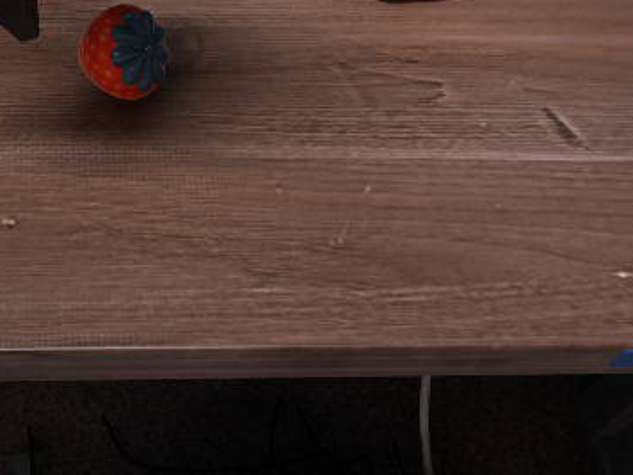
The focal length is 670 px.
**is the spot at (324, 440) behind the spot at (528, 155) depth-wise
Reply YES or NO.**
YES

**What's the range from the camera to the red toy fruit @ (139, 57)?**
12.6 in

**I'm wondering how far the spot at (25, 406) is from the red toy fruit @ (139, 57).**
40.1 in

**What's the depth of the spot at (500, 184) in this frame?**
13.6 in

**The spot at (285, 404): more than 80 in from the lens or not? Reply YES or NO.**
NO

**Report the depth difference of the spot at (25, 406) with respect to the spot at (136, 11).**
32.5 in

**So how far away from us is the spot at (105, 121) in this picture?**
12.9 in

